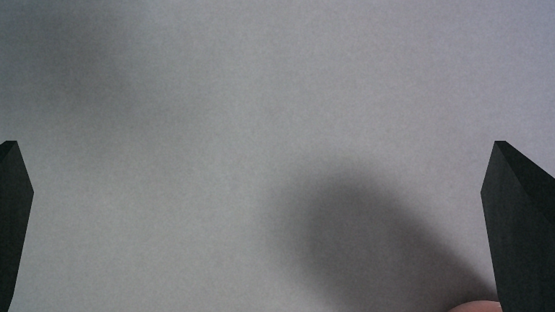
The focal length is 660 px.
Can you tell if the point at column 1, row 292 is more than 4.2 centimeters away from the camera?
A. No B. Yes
B. Yes
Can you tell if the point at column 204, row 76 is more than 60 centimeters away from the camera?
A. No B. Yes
A. No
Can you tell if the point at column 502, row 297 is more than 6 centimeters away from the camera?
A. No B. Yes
B. Yes
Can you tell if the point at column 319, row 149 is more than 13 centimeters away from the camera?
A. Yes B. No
A. Yes
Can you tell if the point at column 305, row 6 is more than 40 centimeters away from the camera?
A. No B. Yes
A. No
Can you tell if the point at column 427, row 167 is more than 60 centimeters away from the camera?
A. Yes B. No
B. No
